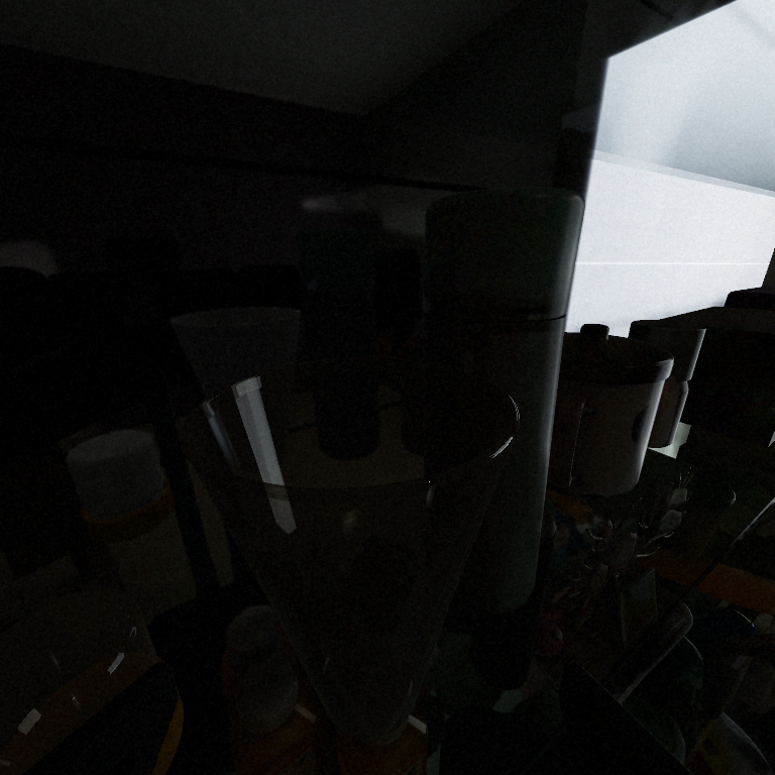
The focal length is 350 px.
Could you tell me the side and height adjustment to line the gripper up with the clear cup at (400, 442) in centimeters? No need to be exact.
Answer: 1 right, 3 up
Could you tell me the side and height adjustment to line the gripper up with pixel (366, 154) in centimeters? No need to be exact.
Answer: 1 left, 17 up
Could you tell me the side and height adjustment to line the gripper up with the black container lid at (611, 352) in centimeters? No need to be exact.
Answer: 16 right, 5 up
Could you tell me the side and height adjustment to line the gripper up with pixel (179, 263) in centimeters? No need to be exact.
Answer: 10 left, 11 up
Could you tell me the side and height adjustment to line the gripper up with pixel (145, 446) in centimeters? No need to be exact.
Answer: 12 left, 2 up
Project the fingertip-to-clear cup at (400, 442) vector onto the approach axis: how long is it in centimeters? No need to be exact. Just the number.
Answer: 8
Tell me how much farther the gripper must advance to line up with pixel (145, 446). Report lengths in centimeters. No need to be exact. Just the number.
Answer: 10
